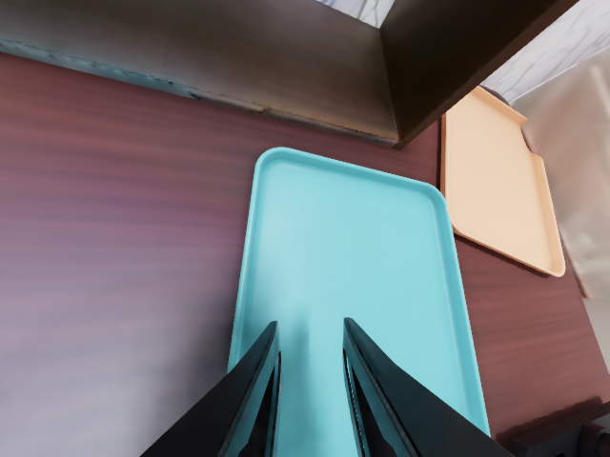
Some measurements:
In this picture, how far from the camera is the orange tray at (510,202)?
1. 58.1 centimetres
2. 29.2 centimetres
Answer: 2
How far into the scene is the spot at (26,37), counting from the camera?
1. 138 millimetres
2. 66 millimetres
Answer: 1
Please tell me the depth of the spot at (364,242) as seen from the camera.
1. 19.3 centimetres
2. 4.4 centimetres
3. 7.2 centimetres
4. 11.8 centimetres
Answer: 1
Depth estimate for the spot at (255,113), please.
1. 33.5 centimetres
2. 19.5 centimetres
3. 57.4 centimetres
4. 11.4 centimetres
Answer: 2
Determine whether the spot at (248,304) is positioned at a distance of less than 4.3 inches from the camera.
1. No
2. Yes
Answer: 1
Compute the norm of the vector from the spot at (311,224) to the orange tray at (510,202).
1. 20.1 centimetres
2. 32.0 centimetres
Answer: 2
